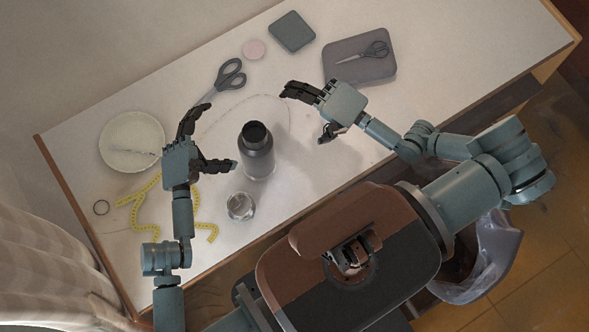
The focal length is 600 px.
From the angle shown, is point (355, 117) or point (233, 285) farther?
point (233, 285)

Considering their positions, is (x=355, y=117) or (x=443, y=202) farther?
(x=355, y=117)

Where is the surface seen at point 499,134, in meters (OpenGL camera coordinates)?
(0.379, 0.059, -1.102)

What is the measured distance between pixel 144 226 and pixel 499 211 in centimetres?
114.9

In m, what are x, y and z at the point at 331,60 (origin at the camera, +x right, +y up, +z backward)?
(0.110, 0.311, -1.772)

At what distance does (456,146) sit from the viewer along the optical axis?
1.46 m

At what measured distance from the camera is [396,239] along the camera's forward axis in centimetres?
99.3

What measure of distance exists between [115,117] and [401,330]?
3.742ft

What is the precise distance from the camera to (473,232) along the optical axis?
84.77 inches

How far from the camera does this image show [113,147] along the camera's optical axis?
172.5cm

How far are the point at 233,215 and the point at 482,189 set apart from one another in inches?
28.55

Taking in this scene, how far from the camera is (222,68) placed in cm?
181.0

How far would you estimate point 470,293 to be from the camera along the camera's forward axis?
1.94 metres

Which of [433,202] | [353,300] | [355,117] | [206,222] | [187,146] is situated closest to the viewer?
[353,300]

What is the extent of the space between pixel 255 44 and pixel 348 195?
3.510 feet

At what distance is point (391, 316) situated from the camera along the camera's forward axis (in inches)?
79.35

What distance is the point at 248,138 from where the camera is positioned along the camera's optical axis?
1.61 metres
